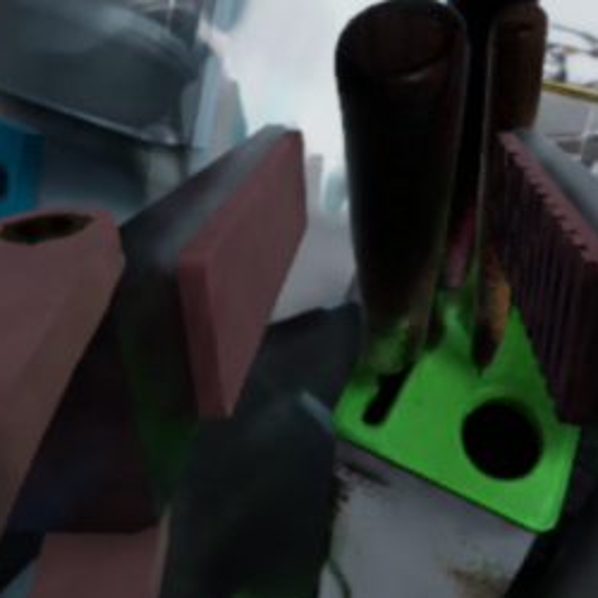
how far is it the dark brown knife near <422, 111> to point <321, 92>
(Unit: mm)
439
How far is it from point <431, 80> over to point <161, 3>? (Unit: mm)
327
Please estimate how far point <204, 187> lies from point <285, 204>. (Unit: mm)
21
